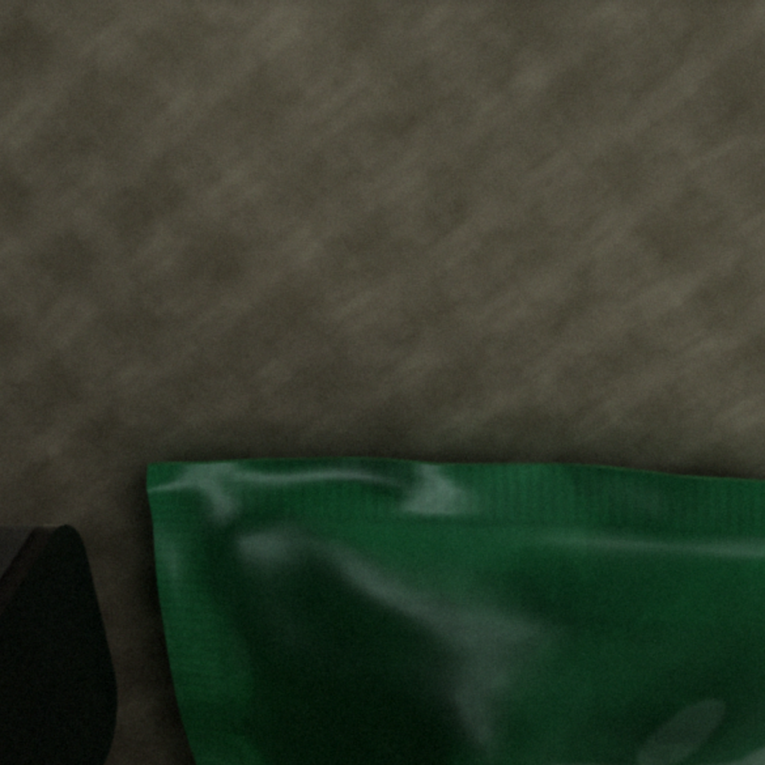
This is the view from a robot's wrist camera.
alignment offset from the gripper axis to the green packet @ (375, 726) (centimetres): 2.4 to the left and 3.1 down
point (126, 561) lateral displacement from the fingertips (centimetres): 5.1 to the left
end effector lateral offset to point (437, 314) (centimetres): 1.6 to the left
required vertical TCP shift to point (437, 314), wrist frame (centimetres): 1.5 up
forward gap from the fingertips along the tool axis to point (437, 314) (centimetres): 2.2
